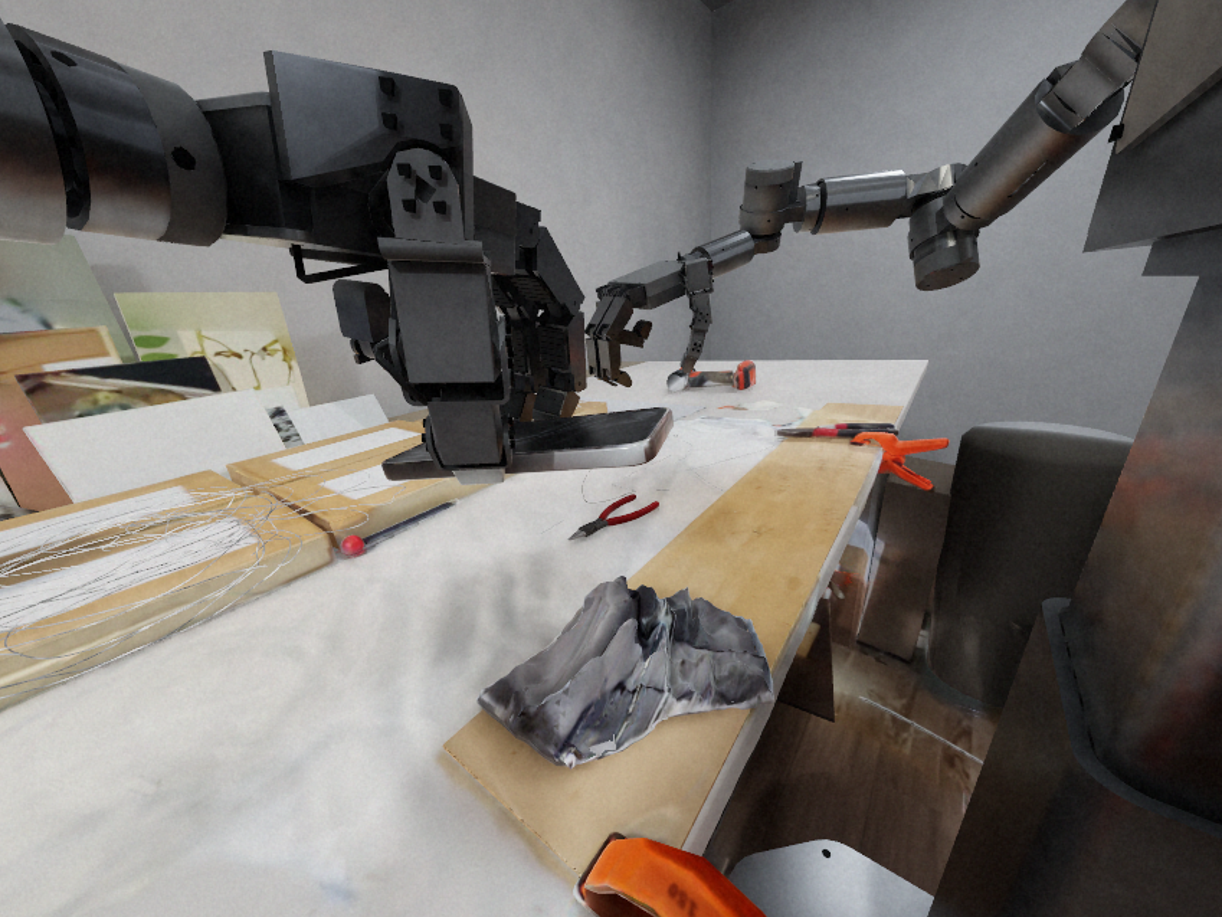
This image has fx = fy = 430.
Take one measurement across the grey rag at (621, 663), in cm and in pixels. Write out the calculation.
Actual size ≈ 20.2 cm
Edges: (483, 709), (751, 621)
Size in the image = sqrt((751 - 483)^2 + (709 - 621)^2) = 282 px
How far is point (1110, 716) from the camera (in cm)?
17.5
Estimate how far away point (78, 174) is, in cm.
12.3
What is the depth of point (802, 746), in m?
1.25
